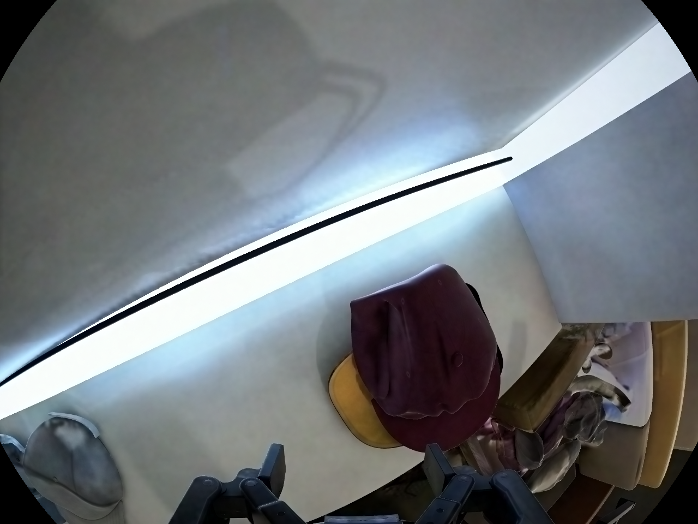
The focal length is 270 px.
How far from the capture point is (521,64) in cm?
14.3

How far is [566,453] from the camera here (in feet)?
1.761

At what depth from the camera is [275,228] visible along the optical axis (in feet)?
0.930

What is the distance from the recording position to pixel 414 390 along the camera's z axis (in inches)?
8.05

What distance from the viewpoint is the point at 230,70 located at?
0.217 feet

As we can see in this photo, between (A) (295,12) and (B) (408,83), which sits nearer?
(A) (295,12)

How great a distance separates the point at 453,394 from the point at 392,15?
24.5cm

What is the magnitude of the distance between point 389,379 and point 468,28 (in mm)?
281

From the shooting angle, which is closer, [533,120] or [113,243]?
[113,243]

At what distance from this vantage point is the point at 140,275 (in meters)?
0.179

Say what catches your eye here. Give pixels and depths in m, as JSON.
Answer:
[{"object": "grey cap", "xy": [95, 433], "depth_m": 0.209}, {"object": "maroon cap", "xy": [440, 350], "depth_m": 0.195}]

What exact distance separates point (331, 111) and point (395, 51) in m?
0.044

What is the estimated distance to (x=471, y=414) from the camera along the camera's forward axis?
0.962 feet

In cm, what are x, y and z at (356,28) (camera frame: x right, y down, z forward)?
(0.3, -8.5, 7.3)

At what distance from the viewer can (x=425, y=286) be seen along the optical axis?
22.1cm

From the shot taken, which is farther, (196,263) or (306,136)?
(196,263)

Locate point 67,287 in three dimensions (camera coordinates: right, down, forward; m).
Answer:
(-0.181, 0.016, 0.105)

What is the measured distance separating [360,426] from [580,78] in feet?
1.790
